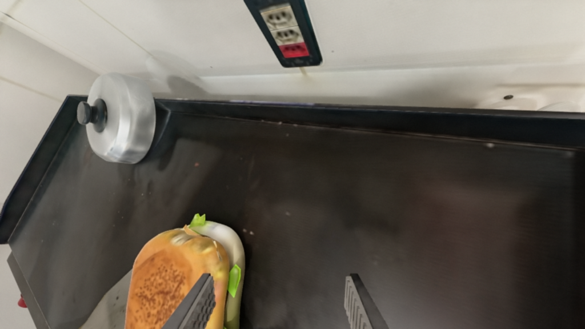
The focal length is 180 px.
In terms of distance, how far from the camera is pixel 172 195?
29.7 cm

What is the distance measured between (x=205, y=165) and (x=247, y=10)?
8.83 inches

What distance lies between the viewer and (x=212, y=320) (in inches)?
6.57

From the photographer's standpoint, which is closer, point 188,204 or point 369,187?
point 369,187

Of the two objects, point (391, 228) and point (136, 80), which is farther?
point (136, 80)

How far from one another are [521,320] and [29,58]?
1101 millimetres

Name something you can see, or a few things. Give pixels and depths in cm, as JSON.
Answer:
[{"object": "round metal lid", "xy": [125, 124], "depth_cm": 29.7}, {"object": "wall socket", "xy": [285, 25], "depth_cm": 22.8}]

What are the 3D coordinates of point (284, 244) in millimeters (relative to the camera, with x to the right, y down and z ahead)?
(-9, 91, 203)

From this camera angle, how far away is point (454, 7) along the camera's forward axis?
165 mm

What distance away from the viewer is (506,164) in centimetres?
15.1

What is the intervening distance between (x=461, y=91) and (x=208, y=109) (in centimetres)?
37.7

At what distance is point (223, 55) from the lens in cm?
33.3

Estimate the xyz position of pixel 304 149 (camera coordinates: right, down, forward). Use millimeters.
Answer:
(16, -19, 228)

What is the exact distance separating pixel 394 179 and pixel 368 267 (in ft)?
0.288

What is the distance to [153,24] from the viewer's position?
30.9 cm

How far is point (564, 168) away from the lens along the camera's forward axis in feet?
0.453

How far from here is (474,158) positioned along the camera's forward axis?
0.161 m

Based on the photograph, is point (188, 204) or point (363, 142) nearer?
point (363, 142)
